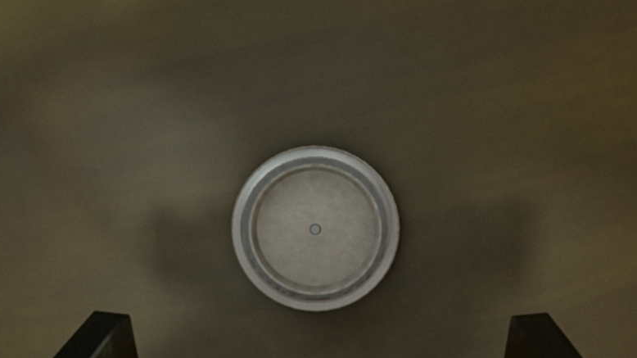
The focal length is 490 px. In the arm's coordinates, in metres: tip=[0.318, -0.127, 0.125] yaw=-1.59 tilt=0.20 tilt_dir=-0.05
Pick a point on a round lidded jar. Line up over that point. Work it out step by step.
Round lidded jar: pixel (327, 208)
Where the gripper would land: (322, 264)
Gap right in the image ≈ 0.002 m
Gap up in the image ≈ 0.021 m
Image right, in the arm's axes = (cos(yaw), sin(yaw)) = (cos(-1.59), sin(-1.59)) = (-0.019, -1.000)
Image up, in the arm's axes = (-sin(yaw), cos(yaw)) = (1.000, -0.019)
Move = gap right × image right + gap up × image up = 0.002 × (-0.019, -1.000) + 0.021 × (1.000, -0.019) = (0.021, -0.002) m
Goal = tip + move = (0.318, -0.127) + (0.021, -0.002) = (0.339, -0.129) m
Length of the move = √(0.021² + (-0.002)²) = 0.021 m
Lined up already (within 0.02 m)? 0.021 ≥ 0.02, so no
